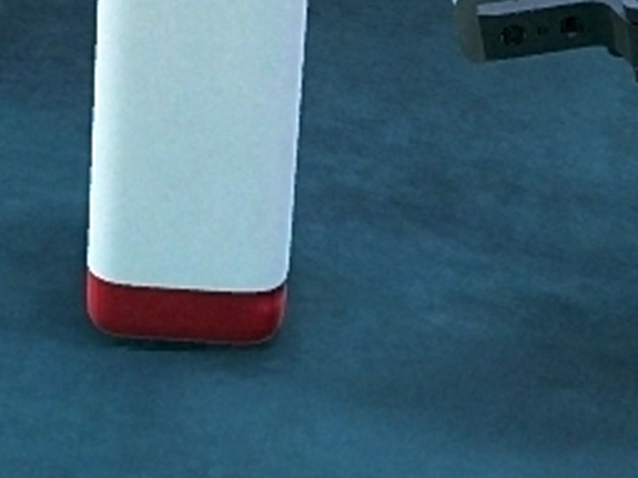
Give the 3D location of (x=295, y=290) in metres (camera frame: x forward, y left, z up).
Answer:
(1.188, 0.007, -0.015)

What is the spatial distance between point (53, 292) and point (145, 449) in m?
0.083

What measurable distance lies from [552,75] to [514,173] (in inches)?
2.57

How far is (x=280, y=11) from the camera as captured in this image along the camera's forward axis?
43.22 inches

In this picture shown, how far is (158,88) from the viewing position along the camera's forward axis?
1110 millimetres

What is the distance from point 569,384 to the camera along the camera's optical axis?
115.4 centimetres

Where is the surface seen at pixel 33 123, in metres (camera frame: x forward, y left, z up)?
(1.261, 0.090, 0.037)

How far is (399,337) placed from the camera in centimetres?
117.0

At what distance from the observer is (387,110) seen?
128.2 cm

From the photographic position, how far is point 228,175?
1.125m

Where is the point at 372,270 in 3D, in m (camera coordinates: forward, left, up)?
(1.200, -0.016, -0.009)

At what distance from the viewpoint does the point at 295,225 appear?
1219mm

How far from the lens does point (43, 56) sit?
1.298 meters

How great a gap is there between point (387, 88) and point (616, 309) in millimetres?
142

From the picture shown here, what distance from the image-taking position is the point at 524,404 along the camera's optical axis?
1.144 m
